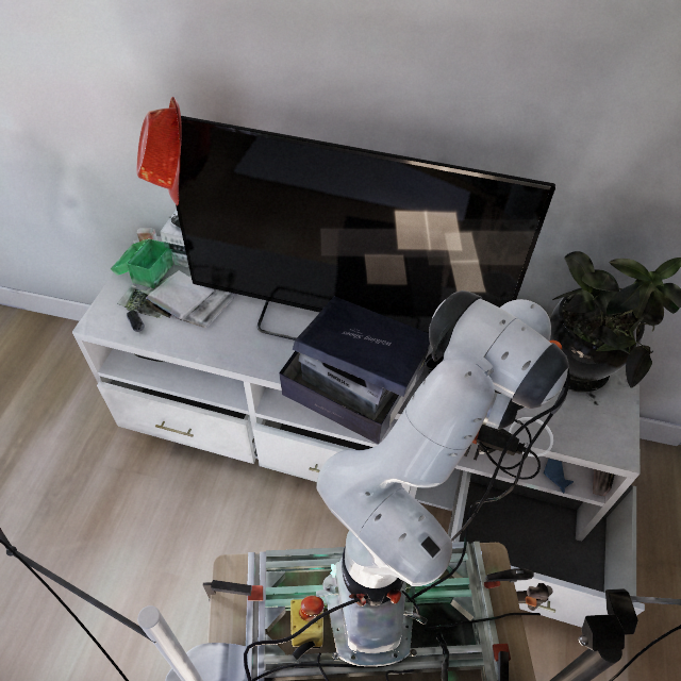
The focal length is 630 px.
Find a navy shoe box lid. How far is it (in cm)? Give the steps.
Location: (398, 360)
Edges: (312, 321), (420, 367)
Size in the image = sqrt((420 - 312)^2 + (367 - 321)^2) = 117 px
Physical size: about 31.1 cm
Distance from the camera = focal length * physical size / size in the image = 630 * 31.1 / 117 = 167.5 cm
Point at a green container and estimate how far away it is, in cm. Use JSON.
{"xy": [139, 259], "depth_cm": 199.2}
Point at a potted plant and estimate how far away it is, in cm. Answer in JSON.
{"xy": [601, 330], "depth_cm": 148.7}
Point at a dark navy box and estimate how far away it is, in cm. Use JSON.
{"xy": [303, 394], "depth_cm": 168.5}
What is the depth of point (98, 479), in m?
2.25
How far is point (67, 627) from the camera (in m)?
1.95
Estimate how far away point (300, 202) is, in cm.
160.4
